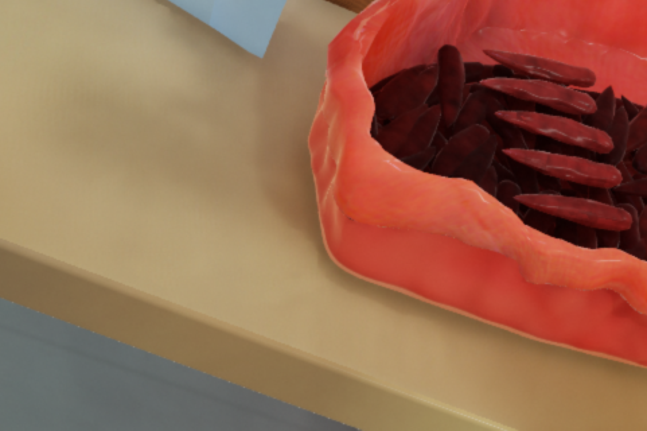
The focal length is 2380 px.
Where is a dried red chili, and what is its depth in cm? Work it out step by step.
Location: (564, 97)
Opposite edges: (494, 78), (596, 109)
Apparent span = √((596 - 494)² + (109 - 78)²) = 107 px
Actual span ≈ 4.4 cm
Depth = focal length × actual span / apparent span = 2380 × 4.4 / 107 = 97.9 cm
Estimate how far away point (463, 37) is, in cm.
100.2
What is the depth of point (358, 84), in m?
0.876
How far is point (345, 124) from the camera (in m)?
0.861
